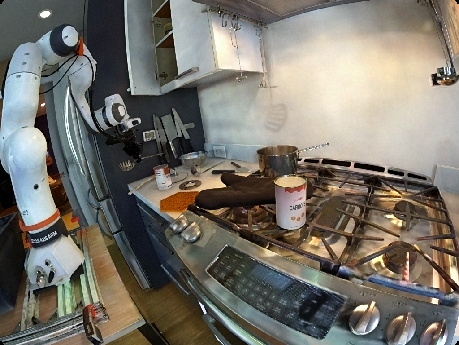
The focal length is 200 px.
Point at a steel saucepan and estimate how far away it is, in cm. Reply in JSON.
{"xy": [274, 165], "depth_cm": 69.2}
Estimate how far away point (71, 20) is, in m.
1.054
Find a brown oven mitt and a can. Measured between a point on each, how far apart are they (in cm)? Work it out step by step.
Brown oven mitt: pixel (237, 196), depth ≈ 55.8 cm
Can: pixel (287, 203), depth ≈ 40.6 cm
Gap across the image ≈ 10.2 cm
Depth gap = 55.8 - 40.6 = 15.2 cm
Total distance = √(gap across the image² + depth gap²) = √(10.2² + 15.2²) = 18.3 cm
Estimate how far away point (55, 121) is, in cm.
159.5
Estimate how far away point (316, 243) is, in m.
0.455
